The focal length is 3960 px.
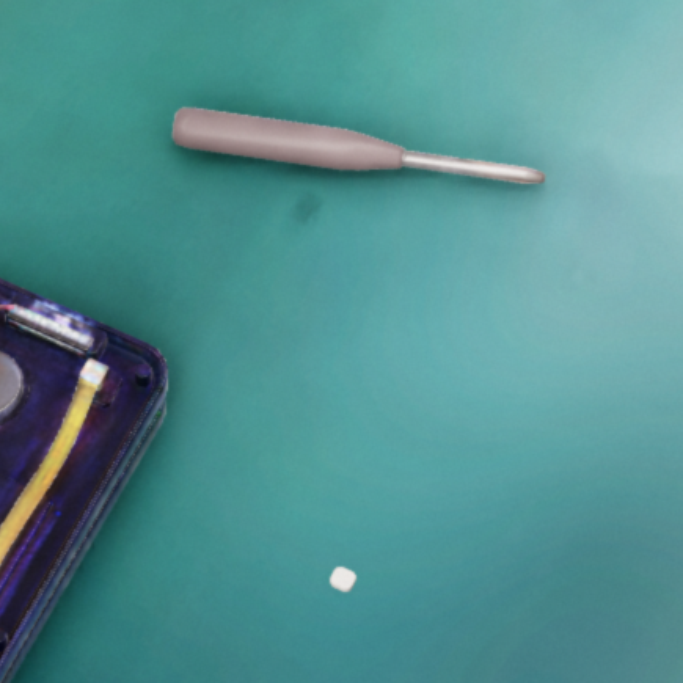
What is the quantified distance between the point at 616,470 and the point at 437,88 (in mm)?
106

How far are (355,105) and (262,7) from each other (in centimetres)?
3.5

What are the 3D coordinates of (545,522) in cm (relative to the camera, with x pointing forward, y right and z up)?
(86.9, 4.5, -4.0)

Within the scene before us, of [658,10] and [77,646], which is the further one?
[658,10]

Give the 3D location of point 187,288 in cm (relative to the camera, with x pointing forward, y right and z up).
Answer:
(89.5, -3.5, 1.2)

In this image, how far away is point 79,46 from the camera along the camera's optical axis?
925mm

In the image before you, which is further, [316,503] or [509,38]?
[509,38]

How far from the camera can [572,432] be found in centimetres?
87.9

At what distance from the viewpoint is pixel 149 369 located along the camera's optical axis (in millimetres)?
864

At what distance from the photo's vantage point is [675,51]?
3.047 feet

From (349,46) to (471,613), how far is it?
0.148 m

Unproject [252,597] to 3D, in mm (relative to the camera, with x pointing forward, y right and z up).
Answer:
(858, -19, -55)

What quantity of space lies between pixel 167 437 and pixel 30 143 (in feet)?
0.271

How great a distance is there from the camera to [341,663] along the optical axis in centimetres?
85.1

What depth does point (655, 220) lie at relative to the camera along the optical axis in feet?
2.973

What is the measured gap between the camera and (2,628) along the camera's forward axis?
0.833 metres

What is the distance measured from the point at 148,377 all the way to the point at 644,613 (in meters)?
0.119

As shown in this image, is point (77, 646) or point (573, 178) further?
point (573, 178)

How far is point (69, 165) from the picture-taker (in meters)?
0.910

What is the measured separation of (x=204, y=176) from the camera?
0.909 meters
